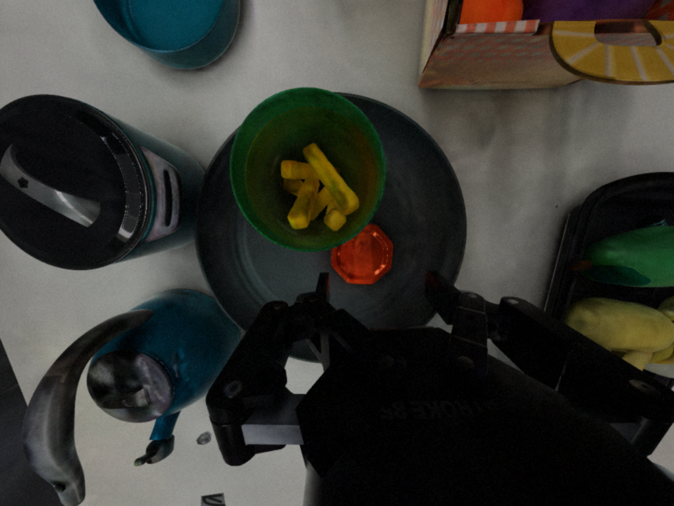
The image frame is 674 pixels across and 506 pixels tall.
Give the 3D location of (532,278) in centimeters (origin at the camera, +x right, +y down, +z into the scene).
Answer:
(22.2, 2.9, 24.0)

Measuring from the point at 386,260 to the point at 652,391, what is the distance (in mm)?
163

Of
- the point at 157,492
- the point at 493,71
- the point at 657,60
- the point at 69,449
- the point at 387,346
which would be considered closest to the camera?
the point at 387,346

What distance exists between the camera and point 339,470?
39 mm

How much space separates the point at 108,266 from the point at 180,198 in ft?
0.604

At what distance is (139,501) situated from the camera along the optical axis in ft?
0.972

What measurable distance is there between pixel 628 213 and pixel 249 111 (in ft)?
1.346

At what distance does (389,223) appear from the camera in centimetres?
22.3

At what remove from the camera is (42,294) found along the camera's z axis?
24.3cm

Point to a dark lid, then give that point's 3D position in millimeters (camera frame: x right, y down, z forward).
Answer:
(101, 189), at (-150, -40, 133)

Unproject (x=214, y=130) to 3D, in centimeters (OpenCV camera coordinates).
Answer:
(-12.3, -12.4, 21.2)

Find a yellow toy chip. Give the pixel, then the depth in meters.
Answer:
(318, 163), 0.137 meters

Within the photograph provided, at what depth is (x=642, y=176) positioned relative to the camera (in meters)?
0.193

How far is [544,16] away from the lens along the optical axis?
153 millimetres

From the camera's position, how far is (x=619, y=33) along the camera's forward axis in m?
0.118

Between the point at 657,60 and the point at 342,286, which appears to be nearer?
the point at 657,60

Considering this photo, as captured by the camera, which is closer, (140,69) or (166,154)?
(166,154)

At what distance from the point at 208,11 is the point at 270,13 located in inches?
2.19

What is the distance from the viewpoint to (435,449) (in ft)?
0.107
